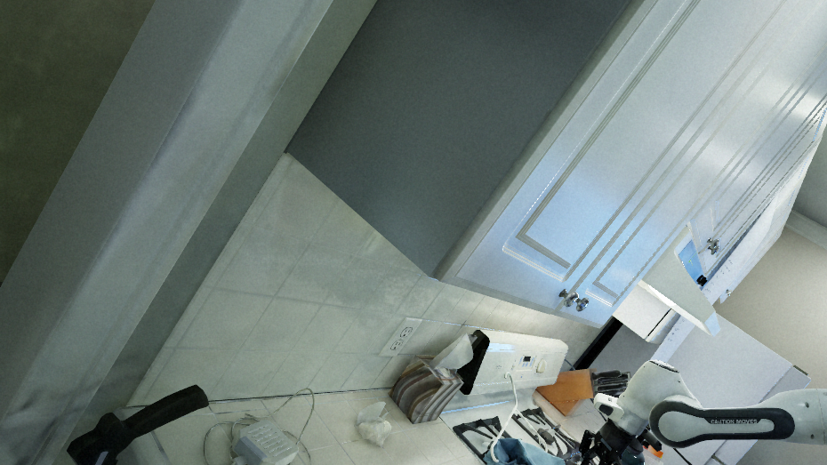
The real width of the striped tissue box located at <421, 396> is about 5.8 in.
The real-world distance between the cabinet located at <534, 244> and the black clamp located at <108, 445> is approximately 22.9 in.
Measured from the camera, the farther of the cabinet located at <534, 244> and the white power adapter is the white power adapter.
